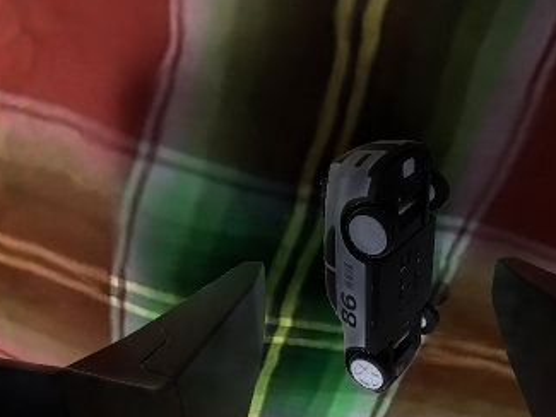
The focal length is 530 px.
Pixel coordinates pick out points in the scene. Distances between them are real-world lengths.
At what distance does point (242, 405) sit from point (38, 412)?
54 mm

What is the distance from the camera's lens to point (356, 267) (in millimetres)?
105

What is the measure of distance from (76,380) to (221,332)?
0.126 ft

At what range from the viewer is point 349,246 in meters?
0.104

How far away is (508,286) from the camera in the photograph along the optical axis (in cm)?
9.7

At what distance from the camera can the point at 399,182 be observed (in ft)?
0.332

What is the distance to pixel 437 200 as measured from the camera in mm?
114

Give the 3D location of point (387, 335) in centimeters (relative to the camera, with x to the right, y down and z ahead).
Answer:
(2.3, 2.8, 11.2)

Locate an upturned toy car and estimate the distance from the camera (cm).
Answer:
[370,205], 10.2 cm

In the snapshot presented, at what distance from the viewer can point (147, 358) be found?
67 millimetres

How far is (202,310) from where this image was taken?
0.083m

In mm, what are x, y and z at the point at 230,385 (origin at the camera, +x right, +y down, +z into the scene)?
(-8, 28, 82)

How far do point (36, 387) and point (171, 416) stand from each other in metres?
0.025

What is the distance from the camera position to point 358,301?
0.109 m
